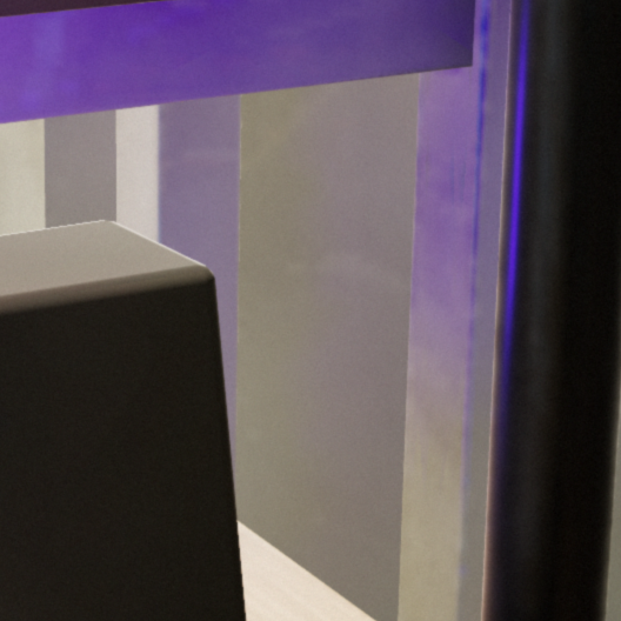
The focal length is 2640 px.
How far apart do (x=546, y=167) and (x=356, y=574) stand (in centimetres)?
131.8

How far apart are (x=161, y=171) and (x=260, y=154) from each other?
19.2cm

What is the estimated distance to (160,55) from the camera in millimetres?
1232

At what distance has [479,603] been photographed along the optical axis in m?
1.42

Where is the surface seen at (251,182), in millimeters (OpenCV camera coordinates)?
(-41, -88, 1827)

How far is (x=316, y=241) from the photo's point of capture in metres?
1.87

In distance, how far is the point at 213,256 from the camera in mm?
1680

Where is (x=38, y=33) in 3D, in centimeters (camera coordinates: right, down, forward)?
(-12.3, -12.5, 119.6)

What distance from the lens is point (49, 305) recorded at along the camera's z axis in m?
0.68

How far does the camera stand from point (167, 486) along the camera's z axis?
0.70 meters

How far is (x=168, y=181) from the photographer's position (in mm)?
1647

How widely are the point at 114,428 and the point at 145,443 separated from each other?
1.0 centimetres

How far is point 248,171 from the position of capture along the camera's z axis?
182.3cm

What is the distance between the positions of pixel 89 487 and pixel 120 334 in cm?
4.1

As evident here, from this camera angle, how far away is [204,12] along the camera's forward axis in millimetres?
1238

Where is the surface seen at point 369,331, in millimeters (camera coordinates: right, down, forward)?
(43, 15, 1915)

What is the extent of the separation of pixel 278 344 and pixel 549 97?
47.66 inches
